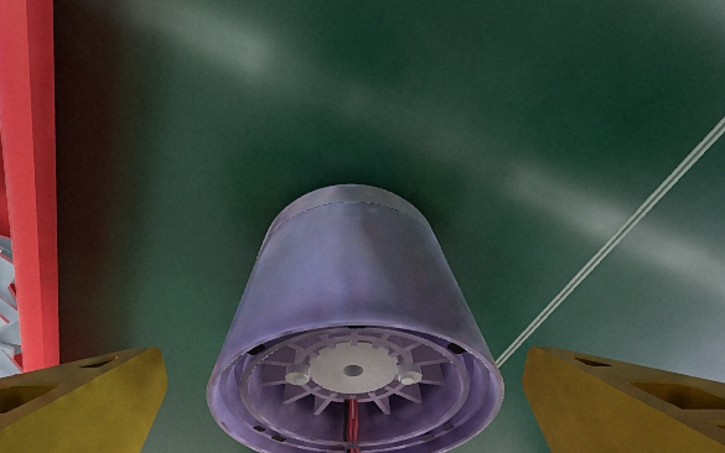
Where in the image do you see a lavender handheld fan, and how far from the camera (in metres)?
(331, 281), 0.053 metres

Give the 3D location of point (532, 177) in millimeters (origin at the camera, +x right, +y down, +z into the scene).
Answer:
(59, -17, 105)

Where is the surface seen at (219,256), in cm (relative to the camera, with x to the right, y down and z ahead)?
(-5.8, 1.2, 10.9)

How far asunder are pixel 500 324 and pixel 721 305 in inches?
3.77

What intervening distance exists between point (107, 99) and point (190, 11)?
0.038 metres

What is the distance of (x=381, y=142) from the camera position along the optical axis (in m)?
0.095

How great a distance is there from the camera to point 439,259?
0.073 metres

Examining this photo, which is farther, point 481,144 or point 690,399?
point 481,144

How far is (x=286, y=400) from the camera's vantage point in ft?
0.252

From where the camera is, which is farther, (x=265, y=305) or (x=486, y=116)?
(x=486, y=116)

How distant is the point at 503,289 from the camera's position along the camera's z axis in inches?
4.94

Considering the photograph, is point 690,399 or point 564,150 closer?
point 690,399

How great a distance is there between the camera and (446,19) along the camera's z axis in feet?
0.268

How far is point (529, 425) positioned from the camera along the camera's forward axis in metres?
0.169

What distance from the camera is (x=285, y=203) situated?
4.00 inches

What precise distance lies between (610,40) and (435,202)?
67mm

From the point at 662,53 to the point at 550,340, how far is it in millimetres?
117

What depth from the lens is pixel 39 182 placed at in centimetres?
6.8
